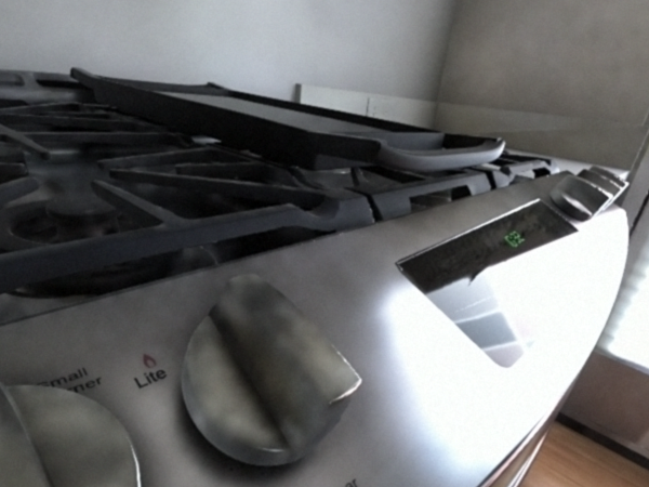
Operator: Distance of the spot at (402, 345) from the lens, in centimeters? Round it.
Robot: about 17cm
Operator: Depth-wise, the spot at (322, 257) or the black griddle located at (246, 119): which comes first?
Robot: the spot at (322, 257)
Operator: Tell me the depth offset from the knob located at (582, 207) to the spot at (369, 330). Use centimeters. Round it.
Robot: about -26cm
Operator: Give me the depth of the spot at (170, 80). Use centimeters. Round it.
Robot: about 76cm
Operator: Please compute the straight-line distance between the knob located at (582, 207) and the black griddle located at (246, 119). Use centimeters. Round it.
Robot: about 37cm
